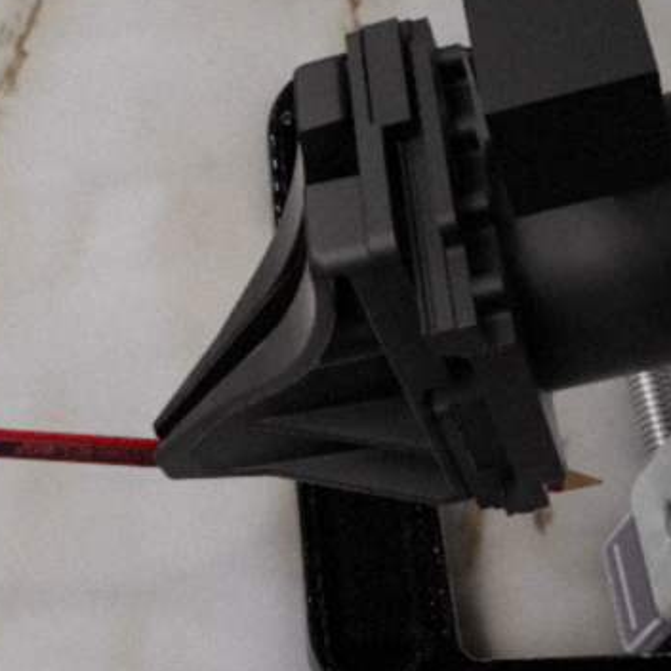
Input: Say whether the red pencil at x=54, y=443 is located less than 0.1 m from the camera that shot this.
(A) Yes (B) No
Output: B
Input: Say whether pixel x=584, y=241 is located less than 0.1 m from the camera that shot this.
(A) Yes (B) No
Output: B
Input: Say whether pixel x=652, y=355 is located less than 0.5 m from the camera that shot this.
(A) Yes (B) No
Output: A
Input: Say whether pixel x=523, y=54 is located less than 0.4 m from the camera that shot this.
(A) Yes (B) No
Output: A
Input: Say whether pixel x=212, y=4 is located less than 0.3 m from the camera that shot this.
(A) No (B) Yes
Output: A
